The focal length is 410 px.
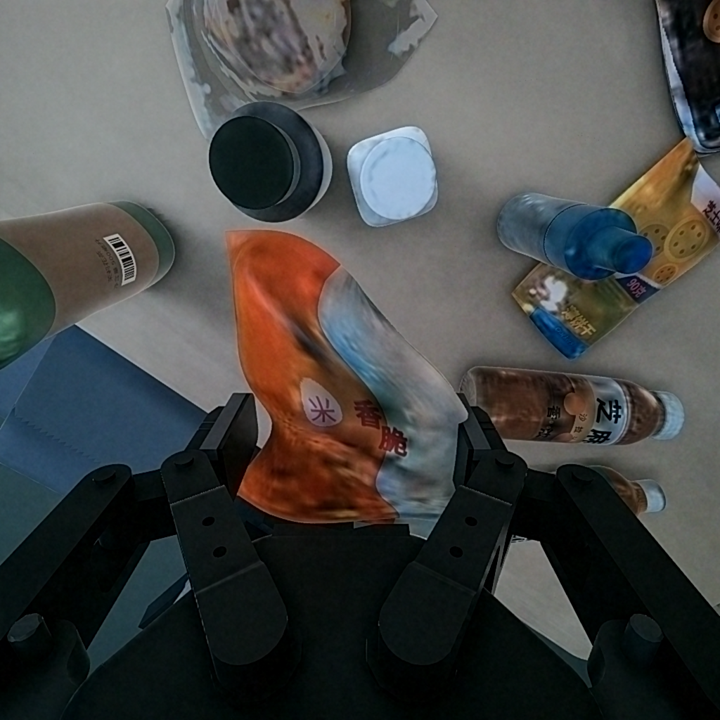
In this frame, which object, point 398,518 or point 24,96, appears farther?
point 24,96

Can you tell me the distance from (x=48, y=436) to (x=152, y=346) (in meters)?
0.320

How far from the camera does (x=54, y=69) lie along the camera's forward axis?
27.6 cm

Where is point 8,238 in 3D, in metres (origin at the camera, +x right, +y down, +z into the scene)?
(-0.161, -0.056, 0.187)

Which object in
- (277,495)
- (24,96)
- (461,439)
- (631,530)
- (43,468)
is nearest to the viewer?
(631,530)

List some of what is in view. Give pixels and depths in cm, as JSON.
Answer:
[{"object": "orange snack packet", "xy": [349, 375], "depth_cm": 12.5}, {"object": "brown drink bottle", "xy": [566, 420], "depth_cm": 32.5}]

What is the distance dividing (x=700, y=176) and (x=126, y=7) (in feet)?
1.335

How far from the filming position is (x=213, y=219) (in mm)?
317

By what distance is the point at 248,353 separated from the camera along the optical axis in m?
0.132

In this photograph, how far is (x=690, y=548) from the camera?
0.473 metres

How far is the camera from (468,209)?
1.031 feet

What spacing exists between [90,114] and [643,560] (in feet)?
1.265

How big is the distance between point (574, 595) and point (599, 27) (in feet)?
1.115

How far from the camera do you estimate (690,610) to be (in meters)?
0.073

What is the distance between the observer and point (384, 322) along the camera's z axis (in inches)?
5.07

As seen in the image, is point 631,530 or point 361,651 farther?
point 631,530

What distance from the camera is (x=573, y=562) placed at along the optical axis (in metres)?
0.105

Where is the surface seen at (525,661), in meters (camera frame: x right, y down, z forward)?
(0.027, 0.049, 0.066)
